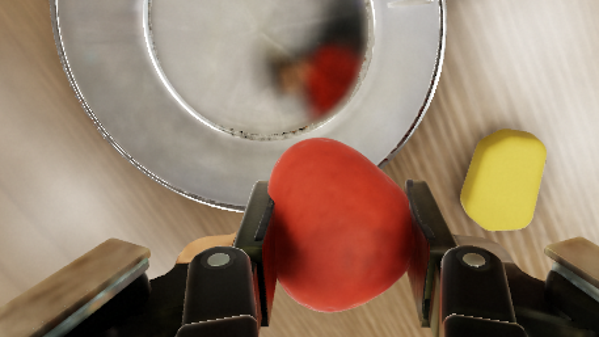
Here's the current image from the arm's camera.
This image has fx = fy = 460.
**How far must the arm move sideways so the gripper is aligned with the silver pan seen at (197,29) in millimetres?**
56 millimetres to the left.

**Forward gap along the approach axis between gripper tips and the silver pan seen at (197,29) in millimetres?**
67 millimetres.

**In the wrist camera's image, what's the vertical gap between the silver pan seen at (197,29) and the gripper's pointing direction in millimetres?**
44 millimetres up.

